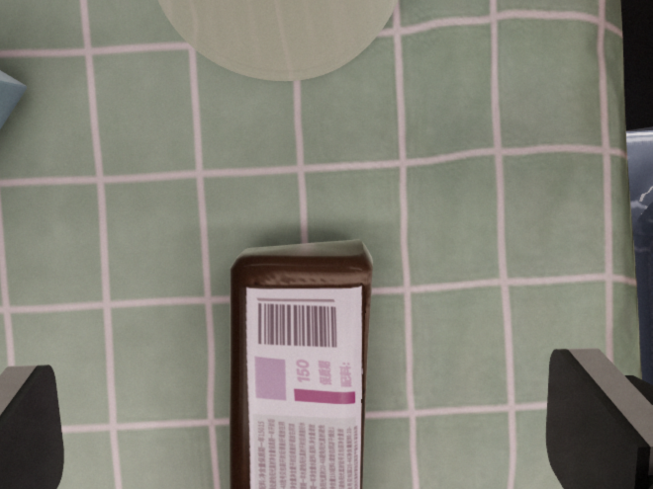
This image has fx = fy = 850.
1. distance left right from fingers to pixel (340, 108)?
right: 0.017 m
2. How far would the fingers have to move in a straight line to touch the dark brown bottle located at (301, 290)?
A) 0.276 m
B) 1.185 m
C) 0.572 m
D) 0.133 m
D)
3. pointing at pixel (580, 176): required horizontal and vertical move
A) right: 0.110 m; up: 0.007 m
B) left: 0.110 m; up: 0.007 m
A)
4. Estimate how far pixel (180, 237) sits to the left or right of the gripper tips.
A) right: 0.045 m
B) left: 0.045 m
B)
